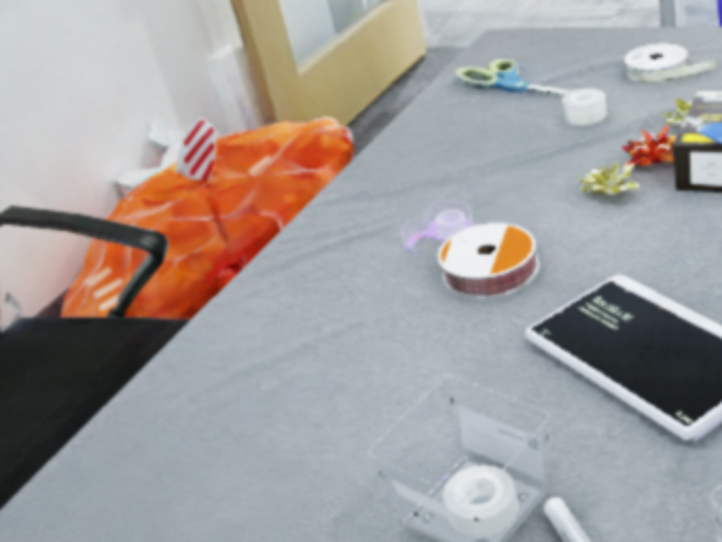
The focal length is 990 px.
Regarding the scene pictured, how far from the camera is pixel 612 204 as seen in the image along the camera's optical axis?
1.058 metres

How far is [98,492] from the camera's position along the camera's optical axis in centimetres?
85.6

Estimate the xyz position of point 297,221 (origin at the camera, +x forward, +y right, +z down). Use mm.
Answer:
(1180, -75, -59)

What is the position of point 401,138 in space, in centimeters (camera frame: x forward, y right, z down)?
(130.9, 5.4, -17.6)

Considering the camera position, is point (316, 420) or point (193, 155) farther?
point (193, 155)

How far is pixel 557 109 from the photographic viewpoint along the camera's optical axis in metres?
1.283

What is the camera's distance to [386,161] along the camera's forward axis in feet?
4.136

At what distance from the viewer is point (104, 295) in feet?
7.231

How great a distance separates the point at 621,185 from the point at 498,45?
0.503 meters

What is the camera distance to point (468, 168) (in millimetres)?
1196

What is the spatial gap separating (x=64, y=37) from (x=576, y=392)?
190.1 cm

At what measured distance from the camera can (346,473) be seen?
0.806 meters

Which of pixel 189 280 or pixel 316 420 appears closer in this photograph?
pixel 316 420

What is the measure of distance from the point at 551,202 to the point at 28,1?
1620mm

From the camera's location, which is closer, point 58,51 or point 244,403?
point 244,403

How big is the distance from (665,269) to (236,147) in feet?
5.358

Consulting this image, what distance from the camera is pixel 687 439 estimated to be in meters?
0.739
